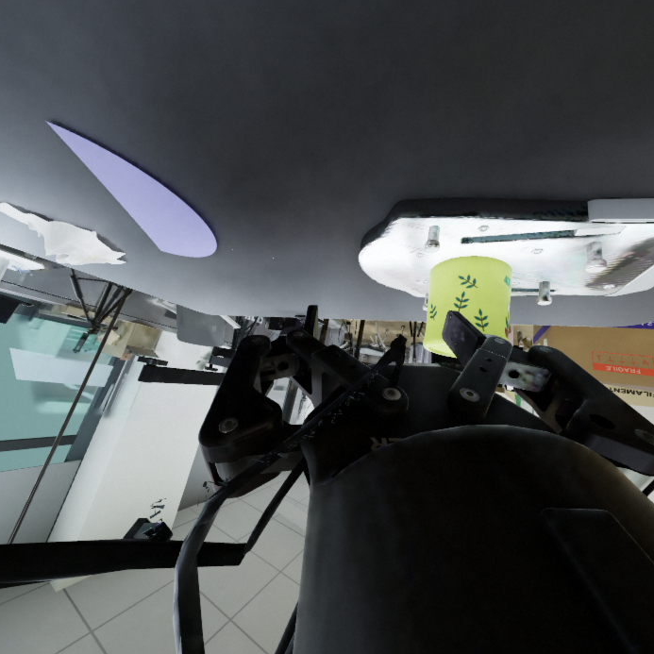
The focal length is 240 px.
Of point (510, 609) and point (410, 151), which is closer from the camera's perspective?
point (510, 609)

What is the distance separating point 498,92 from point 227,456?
216 millimetres

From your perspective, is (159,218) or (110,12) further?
(159,218)

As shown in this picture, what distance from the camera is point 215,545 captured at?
67 mm

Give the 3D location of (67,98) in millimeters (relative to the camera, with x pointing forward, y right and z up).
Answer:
(196, -207, 185)

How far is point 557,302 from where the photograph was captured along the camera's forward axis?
32.9 centimetres

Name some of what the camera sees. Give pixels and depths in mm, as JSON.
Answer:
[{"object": "lilac half round sheet", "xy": [175, 229], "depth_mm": 372}, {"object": "crumpled white sheet", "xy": [69, 242], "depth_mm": 458}, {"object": "tapered plate", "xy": [576, 241], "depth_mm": 185}]

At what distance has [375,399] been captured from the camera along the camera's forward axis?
7.8 centimetres

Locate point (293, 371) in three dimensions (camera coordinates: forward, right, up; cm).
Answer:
(12.3, -1.5, -2.2)

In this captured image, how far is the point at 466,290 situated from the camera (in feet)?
0.761

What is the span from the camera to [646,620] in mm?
22

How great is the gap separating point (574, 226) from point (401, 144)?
14.9cm

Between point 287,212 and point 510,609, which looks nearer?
point 510,609

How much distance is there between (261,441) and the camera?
7.5 centimetres

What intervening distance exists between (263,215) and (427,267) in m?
0.207

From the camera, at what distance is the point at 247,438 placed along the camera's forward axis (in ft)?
0.236

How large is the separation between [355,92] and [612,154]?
16.9 cm

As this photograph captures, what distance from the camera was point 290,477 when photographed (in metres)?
0.073
